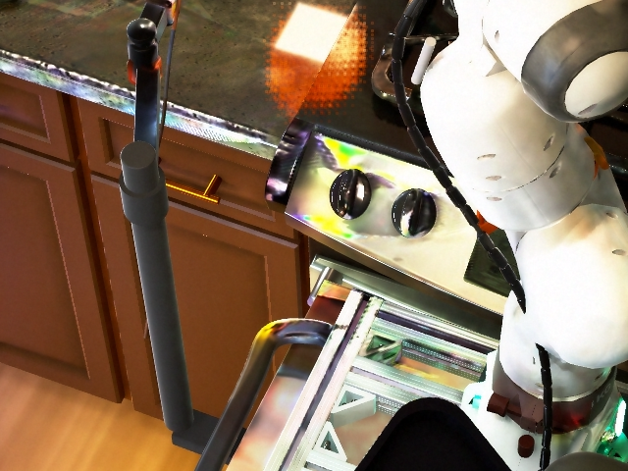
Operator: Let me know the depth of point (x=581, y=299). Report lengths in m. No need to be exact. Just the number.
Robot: 1.9
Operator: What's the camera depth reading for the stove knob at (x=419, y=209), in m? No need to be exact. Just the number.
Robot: 2.4
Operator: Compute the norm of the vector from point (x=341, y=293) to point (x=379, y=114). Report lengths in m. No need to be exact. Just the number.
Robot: 0.2
